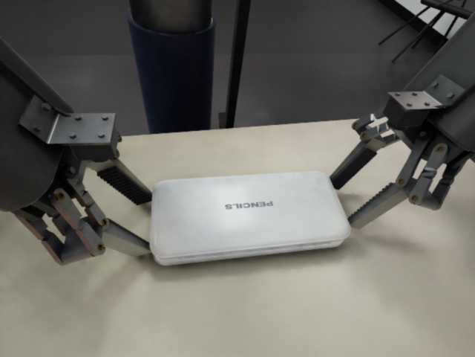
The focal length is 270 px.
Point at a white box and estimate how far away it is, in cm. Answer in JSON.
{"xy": [189, 232], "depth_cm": 25.3}
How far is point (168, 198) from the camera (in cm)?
27.3
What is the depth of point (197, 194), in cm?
27.9
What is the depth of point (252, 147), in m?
0.370
